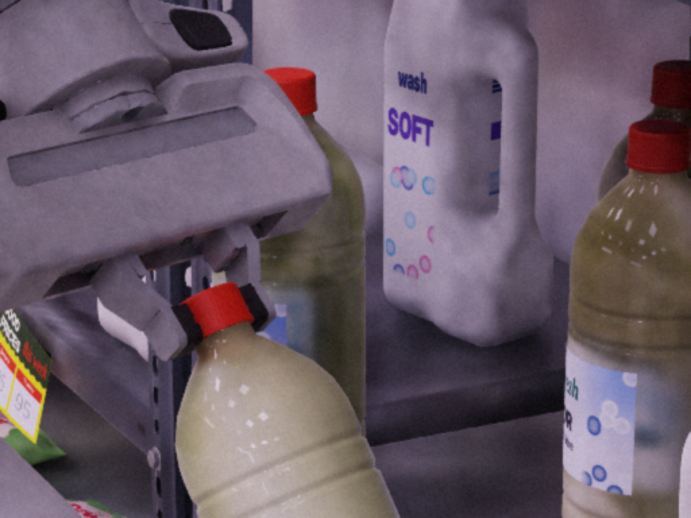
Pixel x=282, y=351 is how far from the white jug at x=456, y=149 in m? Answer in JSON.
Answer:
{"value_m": 0.53}
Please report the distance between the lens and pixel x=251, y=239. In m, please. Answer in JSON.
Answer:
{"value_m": 1.15}
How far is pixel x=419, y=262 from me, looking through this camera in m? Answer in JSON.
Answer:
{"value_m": 1.66}
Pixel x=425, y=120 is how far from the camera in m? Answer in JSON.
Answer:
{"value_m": 1.63}
